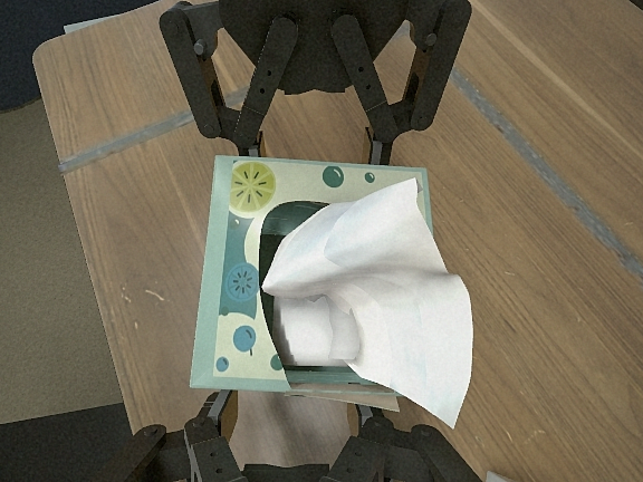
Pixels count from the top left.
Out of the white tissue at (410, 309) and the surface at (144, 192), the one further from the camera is the surface at (144, 192).
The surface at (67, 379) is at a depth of 1.081 m.
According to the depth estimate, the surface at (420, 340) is 0.133 m from the camera.
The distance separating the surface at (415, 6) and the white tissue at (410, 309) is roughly 0.133 m.
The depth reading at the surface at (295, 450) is 0.269 m.
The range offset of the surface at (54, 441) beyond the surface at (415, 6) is 0.319 m.
